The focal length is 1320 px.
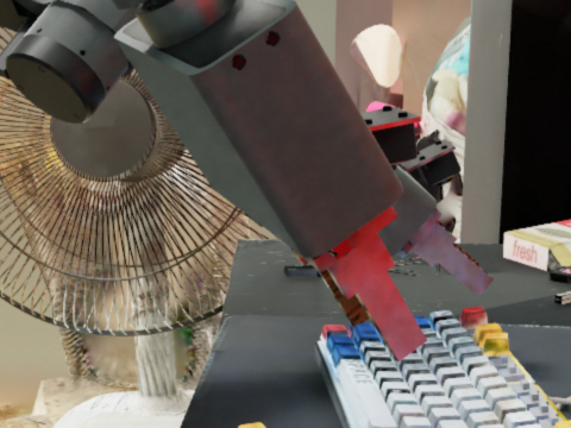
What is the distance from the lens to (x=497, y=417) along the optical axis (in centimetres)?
72.3

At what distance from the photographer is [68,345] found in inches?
65.07

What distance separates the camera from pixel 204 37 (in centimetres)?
49.2

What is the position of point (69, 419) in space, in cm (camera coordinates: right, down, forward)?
(-23.2, 22.1, 143.0)

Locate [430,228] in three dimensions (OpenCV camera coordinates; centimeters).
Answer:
(9.4, 1.0, 85.7)

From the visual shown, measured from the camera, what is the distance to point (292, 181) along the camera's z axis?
473mm

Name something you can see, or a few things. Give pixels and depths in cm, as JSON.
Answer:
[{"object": "white keyboard cable", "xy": [570, 401], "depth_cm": 81.3}]

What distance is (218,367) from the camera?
0.881 meters

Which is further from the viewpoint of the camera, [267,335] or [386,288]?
[267,335]

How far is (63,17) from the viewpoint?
0.771 m

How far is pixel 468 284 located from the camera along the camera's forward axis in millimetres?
873

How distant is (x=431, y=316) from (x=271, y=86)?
45.8 cm

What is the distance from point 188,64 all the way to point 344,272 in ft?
0.374

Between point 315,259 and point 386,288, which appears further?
point 386,288

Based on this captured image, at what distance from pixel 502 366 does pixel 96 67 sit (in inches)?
12.13

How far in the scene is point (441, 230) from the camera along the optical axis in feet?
2.817

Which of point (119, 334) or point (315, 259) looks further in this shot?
point (119, 334)

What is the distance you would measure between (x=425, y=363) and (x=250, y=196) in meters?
0.346
